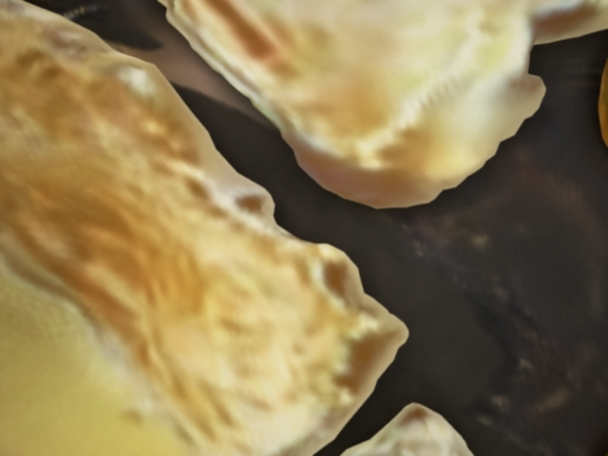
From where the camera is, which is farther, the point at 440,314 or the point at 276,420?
the point at 440,314

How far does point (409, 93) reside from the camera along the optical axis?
0.168 m

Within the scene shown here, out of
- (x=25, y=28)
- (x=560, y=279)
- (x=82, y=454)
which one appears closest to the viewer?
(x=25, y=28)

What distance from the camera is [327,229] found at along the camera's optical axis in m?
0.192

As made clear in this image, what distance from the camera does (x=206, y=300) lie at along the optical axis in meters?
0.162

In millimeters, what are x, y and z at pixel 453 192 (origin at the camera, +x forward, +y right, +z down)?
(192, 51, -12)

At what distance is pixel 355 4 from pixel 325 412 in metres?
0.119

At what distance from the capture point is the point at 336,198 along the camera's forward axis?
0.631 feet

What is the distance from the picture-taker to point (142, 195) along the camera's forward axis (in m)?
0.161

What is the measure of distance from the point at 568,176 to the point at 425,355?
3.05 inches

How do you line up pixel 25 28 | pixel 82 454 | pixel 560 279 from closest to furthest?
pixel 25 28, pixel 82 454, pixel 560 279

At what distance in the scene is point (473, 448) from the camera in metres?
0.194

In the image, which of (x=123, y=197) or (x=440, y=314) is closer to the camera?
(x=123, y=197)

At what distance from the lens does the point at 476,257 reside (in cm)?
19.2

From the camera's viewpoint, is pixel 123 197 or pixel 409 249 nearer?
pixel 123 197

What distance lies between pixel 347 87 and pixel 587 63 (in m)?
0.088

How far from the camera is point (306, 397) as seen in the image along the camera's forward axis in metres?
0.161

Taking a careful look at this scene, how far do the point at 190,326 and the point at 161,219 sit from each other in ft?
0.105

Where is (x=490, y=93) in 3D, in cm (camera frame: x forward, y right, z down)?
(17.0, 5.6, -4.0)

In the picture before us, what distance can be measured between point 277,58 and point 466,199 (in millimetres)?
80

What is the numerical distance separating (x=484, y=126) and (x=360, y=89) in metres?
0.039

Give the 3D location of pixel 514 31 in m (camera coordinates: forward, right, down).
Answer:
(0.166, 0.062, -0.058)

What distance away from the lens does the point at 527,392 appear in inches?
7.61
